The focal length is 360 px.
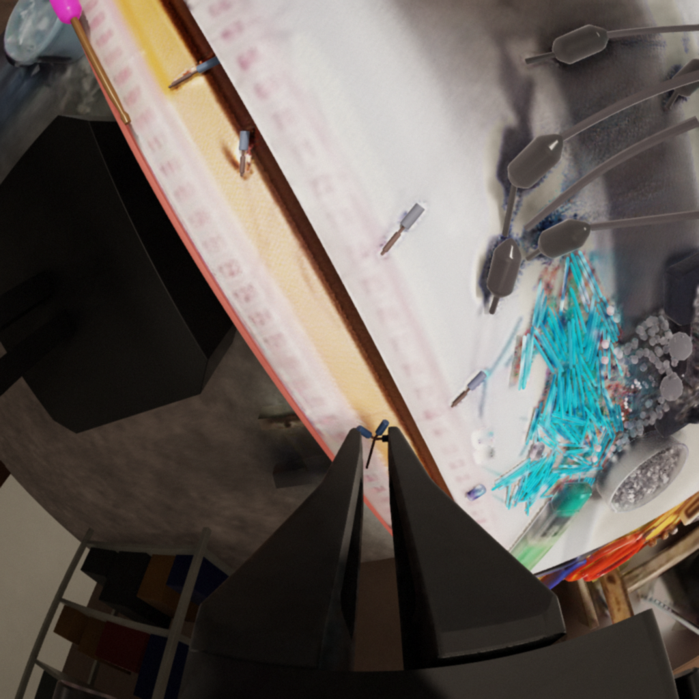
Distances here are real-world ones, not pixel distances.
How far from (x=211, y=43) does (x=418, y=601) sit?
133 millimetres

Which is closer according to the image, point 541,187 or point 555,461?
point 541,187

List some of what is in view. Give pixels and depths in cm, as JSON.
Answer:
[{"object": "bead tin", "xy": [636, 447], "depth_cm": 12.3}, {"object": "clear green tube", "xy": [554, 518], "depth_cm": 14.0}]

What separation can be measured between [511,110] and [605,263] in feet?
0.180

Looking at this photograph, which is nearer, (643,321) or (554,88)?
(554,88)

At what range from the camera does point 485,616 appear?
36 mm

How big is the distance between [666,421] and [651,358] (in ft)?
0.140

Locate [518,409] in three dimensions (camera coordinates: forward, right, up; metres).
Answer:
(0.118, 0.061, -0.022)

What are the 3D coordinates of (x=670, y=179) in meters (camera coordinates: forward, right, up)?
(0.072, 0.104, 0.055)

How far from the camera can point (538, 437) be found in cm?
12.3

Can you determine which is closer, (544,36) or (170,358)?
(544,36)

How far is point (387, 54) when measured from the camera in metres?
0.066

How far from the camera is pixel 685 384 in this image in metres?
0.106

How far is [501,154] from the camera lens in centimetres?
7.7

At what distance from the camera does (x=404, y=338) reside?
0.345 feet

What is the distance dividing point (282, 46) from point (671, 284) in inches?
5.40

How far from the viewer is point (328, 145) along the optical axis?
79 millimetres

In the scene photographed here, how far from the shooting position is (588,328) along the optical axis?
0.325 feet
